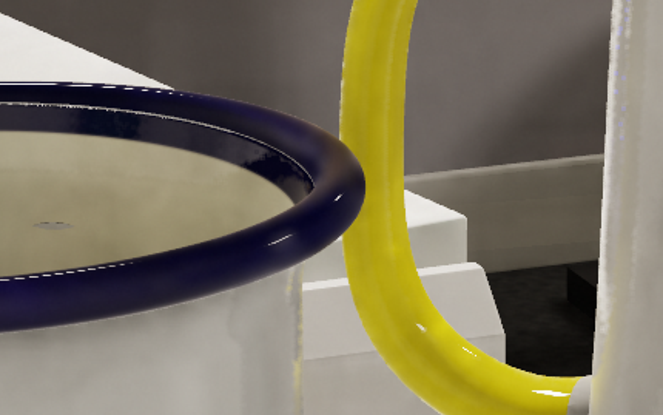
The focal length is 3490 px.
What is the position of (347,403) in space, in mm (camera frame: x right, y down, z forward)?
(4, 45, 804)

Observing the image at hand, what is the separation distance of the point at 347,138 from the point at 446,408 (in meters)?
0.039

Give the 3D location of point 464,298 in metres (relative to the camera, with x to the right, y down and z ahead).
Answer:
(0.031, 0.021, 0.816)

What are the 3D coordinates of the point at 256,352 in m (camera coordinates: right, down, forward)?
(-0.008, 0.015, 0.369)

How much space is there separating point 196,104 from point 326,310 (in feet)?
1.289

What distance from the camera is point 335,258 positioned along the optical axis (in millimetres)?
1150

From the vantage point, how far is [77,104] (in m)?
0.423

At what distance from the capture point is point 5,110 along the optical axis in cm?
42.3

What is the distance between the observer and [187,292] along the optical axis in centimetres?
34.9

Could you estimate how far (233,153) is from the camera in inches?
16.06

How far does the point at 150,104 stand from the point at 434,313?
0.067 m

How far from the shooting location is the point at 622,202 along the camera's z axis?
43.0cm

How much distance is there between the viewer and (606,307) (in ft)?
1.438

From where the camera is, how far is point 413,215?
1.175m

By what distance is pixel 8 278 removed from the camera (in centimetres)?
34.3
